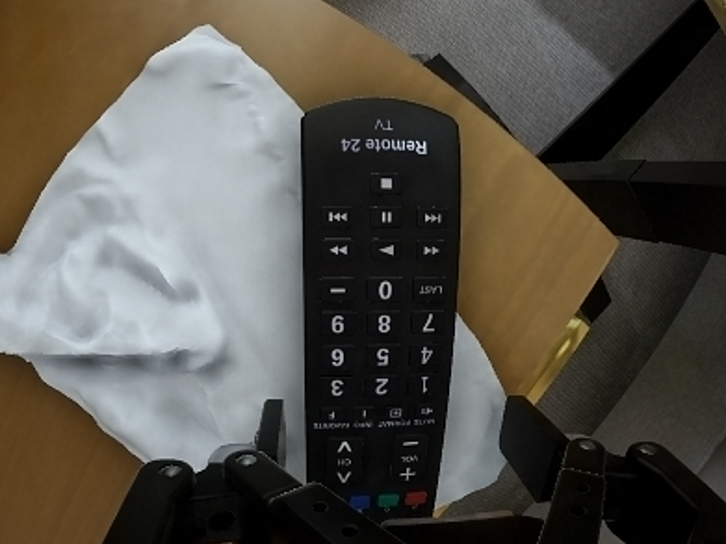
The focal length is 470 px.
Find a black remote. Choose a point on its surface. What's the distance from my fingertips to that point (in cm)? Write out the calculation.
Where the fingertips would meet: pixel (393, 411), depth ≈ 16.6 cm
Black remote: pixel (372, 320), depth ≈ 14.2 cm
Ahead = object depth - fingertip depth = 14.2 - 16.6 = -2.4 cm
Right of the fingertips ≈ -1.2 cm
Down from the fingertips ≈ -3.2 cm
Total distance = √(ahead² + right² + down²) = √((-2.4)² + (-1.2)² + (-3.2)²) = 4.2 cm
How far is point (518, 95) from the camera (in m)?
0.807
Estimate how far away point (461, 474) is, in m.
0.184
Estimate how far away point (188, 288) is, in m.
0.155
